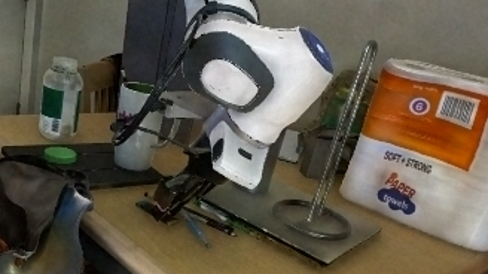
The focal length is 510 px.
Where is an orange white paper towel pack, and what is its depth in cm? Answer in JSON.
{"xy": [429, 174], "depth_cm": 96.8}
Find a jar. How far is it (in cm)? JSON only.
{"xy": [67, 93], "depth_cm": 102.0}
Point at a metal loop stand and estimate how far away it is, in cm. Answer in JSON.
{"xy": [348, 231], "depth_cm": 84.8}
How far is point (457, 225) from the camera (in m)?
0.95
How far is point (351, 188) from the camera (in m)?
1.06
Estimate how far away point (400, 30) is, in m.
1.28
